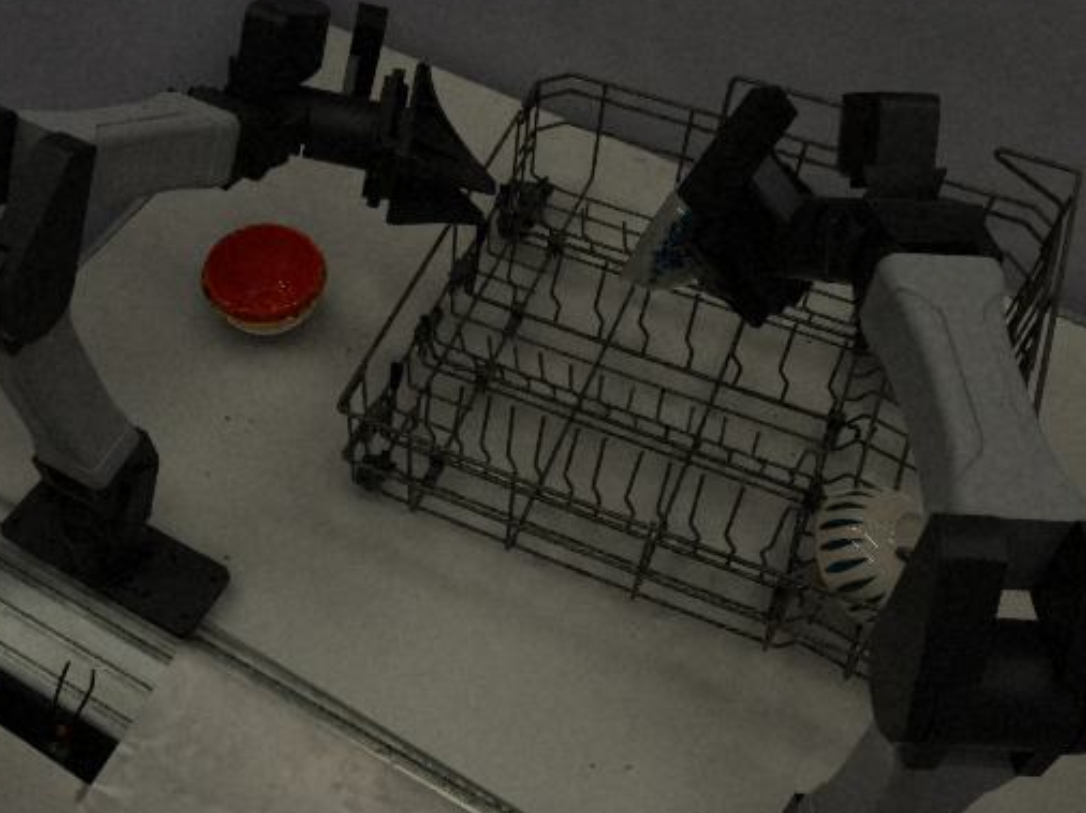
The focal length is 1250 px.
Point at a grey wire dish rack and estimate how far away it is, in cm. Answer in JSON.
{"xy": [378, 464], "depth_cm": 109.1}
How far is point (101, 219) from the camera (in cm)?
136.4
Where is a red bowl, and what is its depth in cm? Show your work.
Position in the image: (241, 273)
Opposite edges: (204, 273), (321, 273)
Span in pixels = 321 - 204 = 117 px
Real span ≈ 11.1 cm
Depth = focal length · real span / span in pixels = 1250 · 11.1 / 117 = 118.6 cm
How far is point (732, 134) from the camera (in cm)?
80.3
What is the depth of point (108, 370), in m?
1.21
